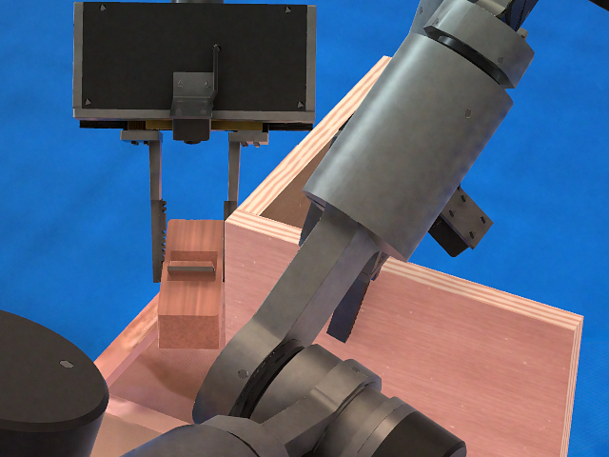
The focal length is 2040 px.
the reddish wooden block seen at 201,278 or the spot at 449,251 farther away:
the reddish wooden block seen at 201,278
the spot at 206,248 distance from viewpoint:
4.5 feet
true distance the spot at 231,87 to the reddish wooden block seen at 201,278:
0.4 feet
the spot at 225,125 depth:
4.4 feet
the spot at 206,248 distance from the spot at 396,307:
0.8 feet
